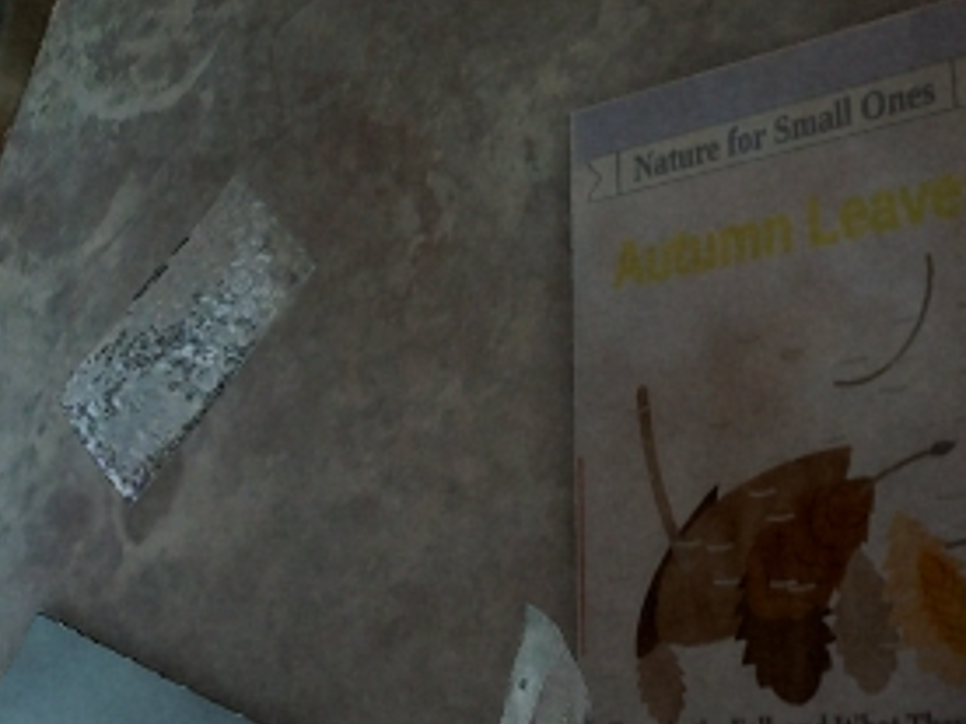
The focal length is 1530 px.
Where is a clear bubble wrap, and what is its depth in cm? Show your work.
Location: (257, 278)
Opposite edges: (91, 453), (283, 218)
Apparent size = √((283 − 91)² + (453 − 218)²) = 303 px
Physical size ≈ 12.6 cm
Depth = focal length × physical size ÷ apparent size = 1530 × 12.6 ÷ 303 = 63.6 cm
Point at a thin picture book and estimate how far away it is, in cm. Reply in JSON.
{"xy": [778, 603], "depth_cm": 44.2}
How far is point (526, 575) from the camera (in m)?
0.503
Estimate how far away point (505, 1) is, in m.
0.563
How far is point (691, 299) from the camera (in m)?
0.482
